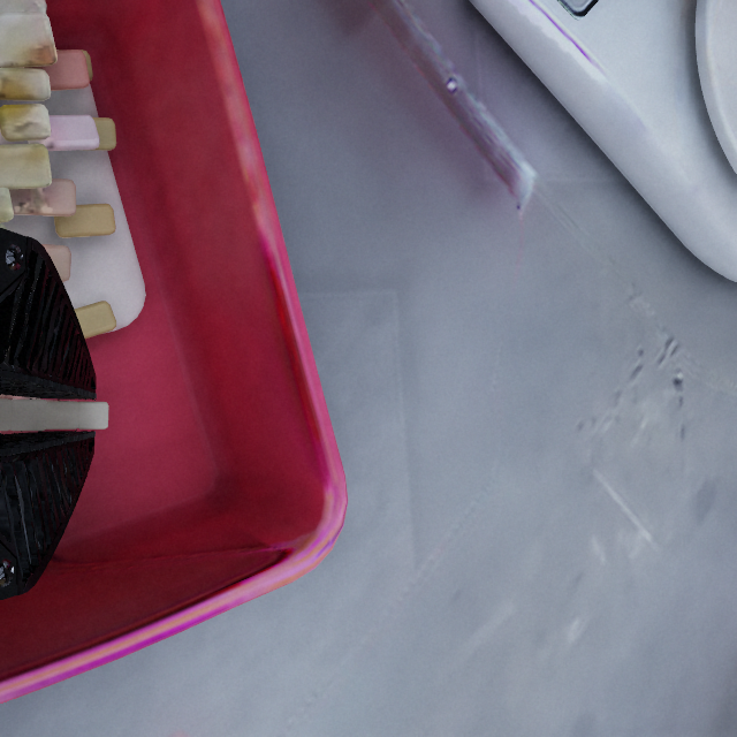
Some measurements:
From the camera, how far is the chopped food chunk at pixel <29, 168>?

It's roughly 227 mm from the lens.

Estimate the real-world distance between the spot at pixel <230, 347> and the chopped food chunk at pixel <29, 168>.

My estimate is 72 mm.

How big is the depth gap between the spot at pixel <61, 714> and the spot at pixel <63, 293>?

That's about 78 mm.

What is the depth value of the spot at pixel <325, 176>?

Maybe 292 mm.

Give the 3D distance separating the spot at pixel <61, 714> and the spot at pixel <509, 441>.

roughly 174 mm

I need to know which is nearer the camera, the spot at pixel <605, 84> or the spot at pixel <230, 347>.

The nearer one is the spot at pixel <230, 347>.

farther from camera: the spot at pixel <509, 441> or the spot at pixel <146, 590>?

It's the spot at pixel <509, 441>.

